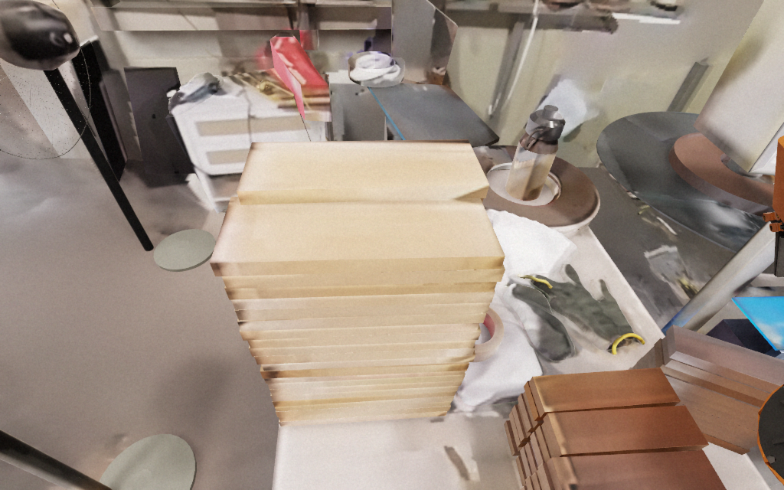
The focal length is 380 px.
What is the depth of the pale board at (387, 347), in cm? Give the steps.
Physical size ≈ 25.5 cm
Edge pixels: (249, 351), (473, 345)
Size in pixels = √((473 - 249)² + (351 - 345)²) = 224 px
Distance from the camera = focal length · physical size / size in pixels = 380 · 25.5 / 224 = 43.3 cm
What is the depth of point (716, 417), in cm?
54.2
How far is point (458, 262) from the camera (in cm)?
34.0
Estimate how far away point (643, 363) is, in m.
0.574
